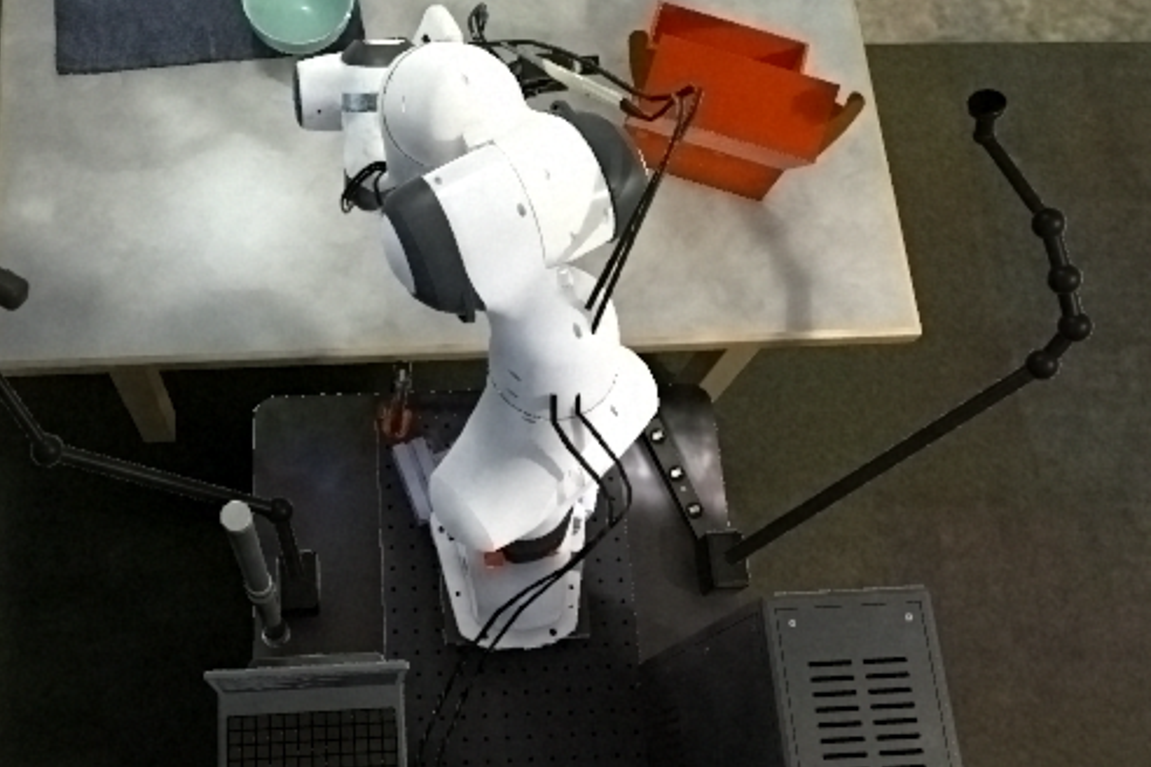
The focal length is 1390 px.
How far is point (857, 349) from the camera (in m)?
2.607
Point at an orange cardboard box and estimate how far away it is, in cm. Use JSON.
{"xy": [768, 120], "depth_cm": 158.0}
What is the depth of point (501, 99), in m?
1.111
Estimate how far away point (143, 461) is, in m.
2.476
